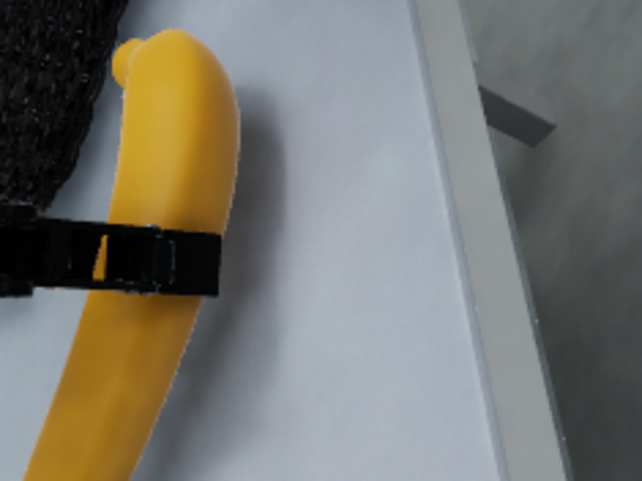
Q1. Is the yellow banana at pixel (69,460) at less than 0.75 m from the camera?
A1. Yes.

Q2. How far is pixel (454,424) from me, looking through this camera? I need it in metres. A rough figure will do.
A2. 0.38

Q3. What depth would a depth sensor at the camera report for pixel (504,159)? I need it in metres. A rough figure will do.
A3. 1.72

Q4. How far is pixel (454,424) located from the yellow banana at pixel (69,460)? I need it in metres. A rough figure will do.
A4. 0.13

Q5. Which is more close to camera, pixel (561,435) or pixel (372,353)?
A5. pixel (372,353)

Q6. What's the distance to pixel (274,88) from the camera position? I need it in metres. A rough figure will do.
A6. 0.52

